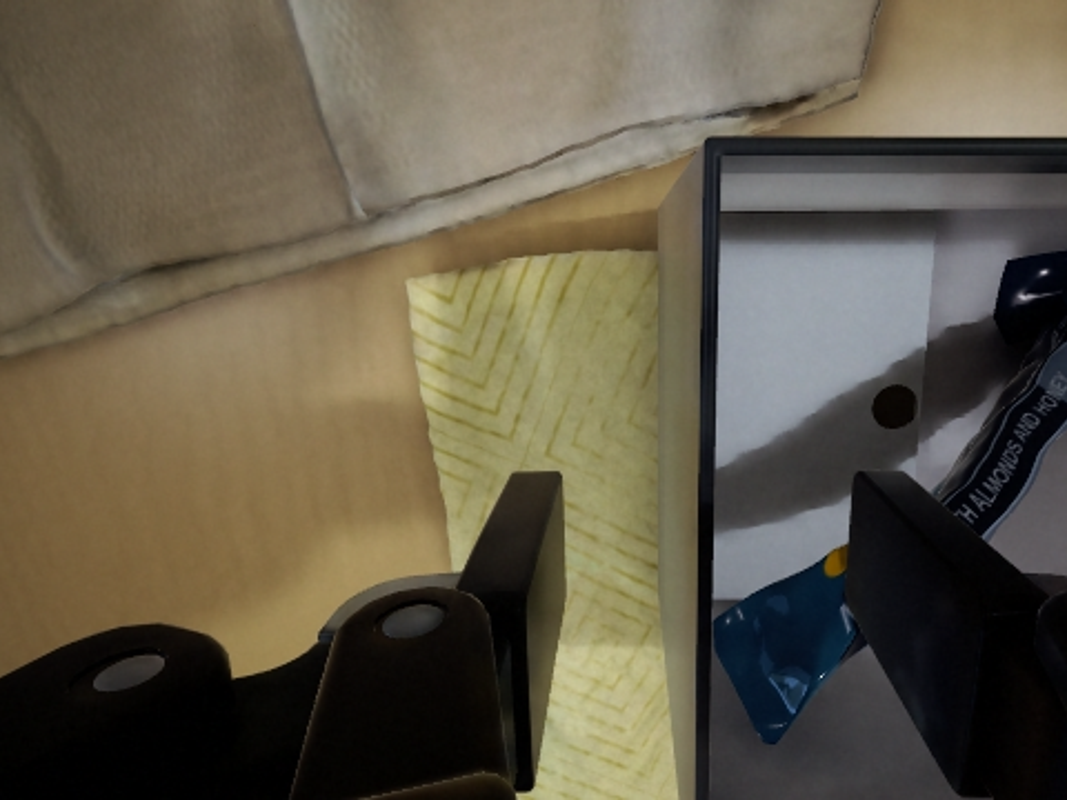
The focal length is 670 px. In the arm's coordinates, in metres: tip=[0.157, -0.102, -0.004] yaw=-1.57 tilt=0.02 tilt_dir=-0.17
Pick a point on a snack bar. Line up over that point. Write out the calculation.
Snack bar: pixel (1014, 432)
Where the gripper would land: (697, 506)
Offset right in the image ≈ 0.072 m
Offset up in the image ≈ 0.003 m
Image right, in the arm's axes = (cos(yaw), sin(yaw)) = (cos(-1.57), sin(-1.57)) = (0.001, -1.000)
Image up, in the arm's axes = (-sin(yaw), cos(yaw)) = (1.000, 0.001)
Move = offset right · image right + offset up · image up = 0.072 · (0.001, -1.000) + 0.003 · (1.000, 0.001) = (0.003, -0.072) m
Goal = tip + move = (0.157, -0.102) + (0.003, -0.072) = (0.160, -0.174) m
Distance to move = √(0.003² + (-0.072)²) = 0.072 m
Lined up before the move (within 0.02 m)? 0.072 ≥ 0.02, so no
